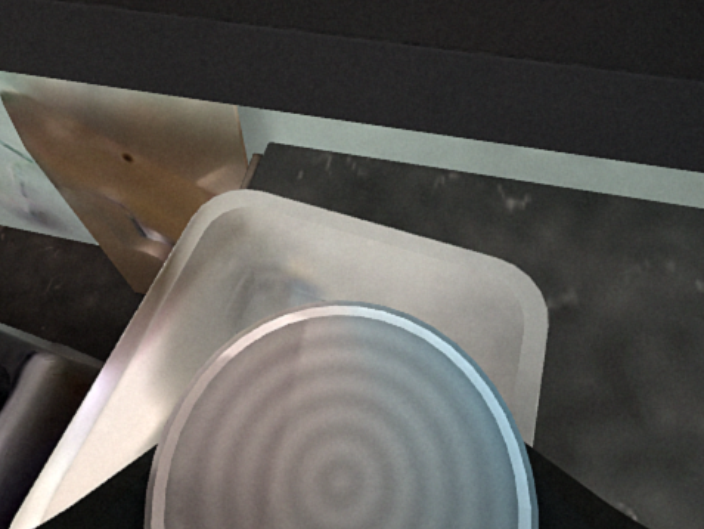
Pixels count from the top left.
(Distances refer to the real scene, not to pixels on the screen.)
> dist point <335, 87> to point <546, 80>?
47 millimeters
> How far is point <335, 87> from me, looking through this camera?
104 millimeters
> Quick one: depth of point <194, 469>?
84 millimeters
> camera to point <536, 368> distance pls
166 millimeters
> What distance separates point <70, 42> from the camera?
107 millimeters
